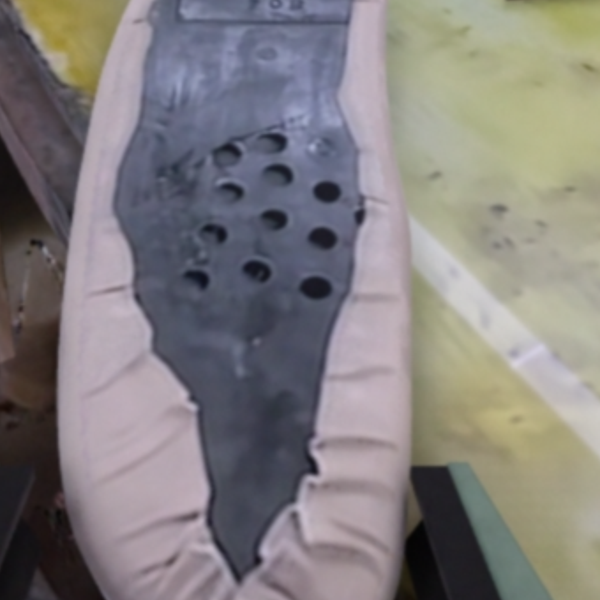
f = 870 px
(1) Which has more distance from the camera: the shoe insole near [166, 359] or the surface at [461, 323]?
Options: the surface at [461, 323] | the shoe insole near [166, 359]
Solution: the surface at [461, 323]
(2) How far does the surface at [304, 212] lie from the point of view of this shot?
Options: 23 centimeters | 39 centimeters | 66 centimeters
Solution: 23 centimeters
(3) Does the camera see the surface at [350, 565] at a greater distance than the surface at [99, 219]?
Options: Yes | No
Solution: No
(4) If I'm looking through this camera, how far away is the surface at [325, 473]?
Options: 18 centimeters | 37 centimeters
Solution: 18 centimeters
